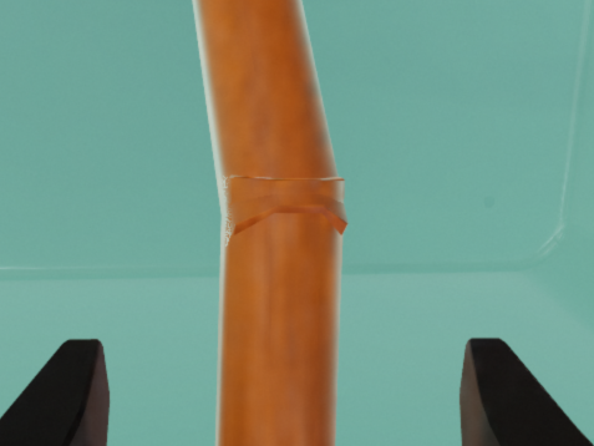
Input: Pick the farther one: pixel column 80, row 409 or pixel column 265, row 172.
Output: Checking pixel column 80, row 409 against pixel column 265, row 172, the farther from the camera turns out to be pixel column 265, row 172.
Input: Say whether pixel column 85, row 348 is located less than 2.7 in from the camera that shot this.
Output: No
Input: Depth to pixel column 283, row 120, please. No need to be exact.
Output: From where the picture was taken, pixel column 283, row 120 is about 5 in away.
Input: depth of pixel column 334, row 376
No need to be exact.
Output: In camera coordinates, pixel column 334, row 376 has a depth of 5 in.
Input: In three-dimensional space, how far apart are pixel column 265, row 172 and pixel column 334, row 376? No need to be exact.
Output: The distance from pixel column 265, row 172 to pixel column 334, row 376 is 1 in.
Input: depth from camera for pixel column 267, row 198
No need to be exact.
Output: From the viewpoint of this photo, pixel column 267, row 198 is 5 in away.
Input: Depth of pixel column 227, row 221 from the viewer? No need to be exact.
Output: In camera coordinates, pixel column 227, row 221 has a depth of 5 in.
